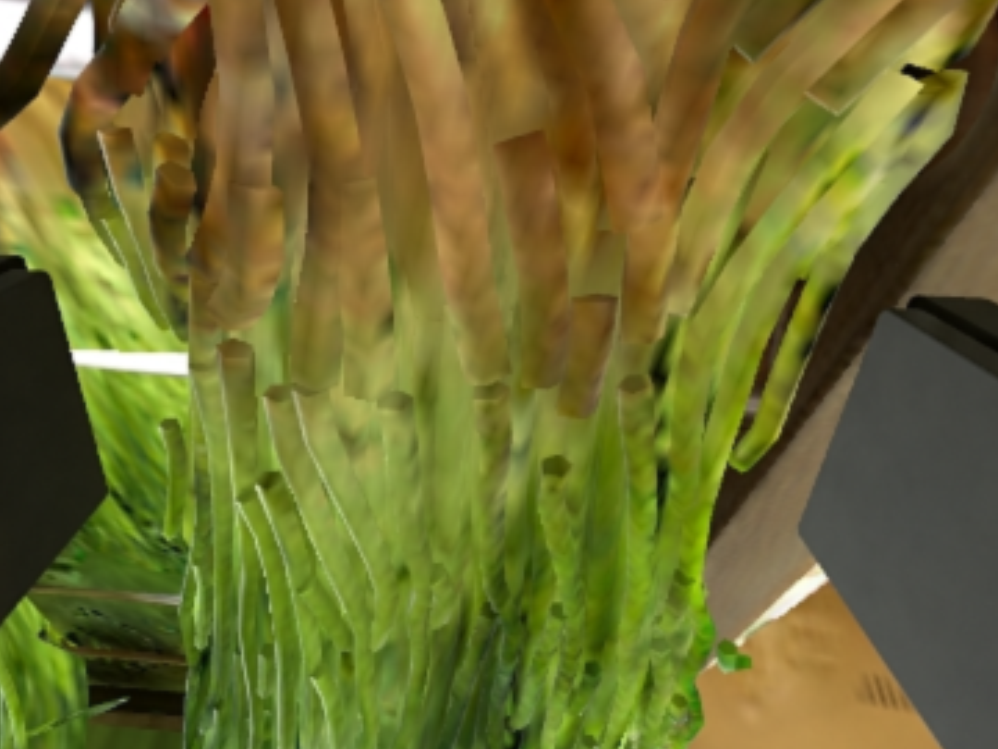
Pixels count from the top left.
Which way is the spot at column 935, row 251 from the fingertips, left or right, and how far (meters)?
right 0.063 meters
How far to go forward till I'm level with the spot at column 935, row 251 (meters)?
0.029 meters
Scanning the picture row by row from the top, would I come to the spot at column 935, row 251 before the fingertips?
yes
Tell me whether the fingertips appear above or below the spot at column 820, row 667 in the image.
above
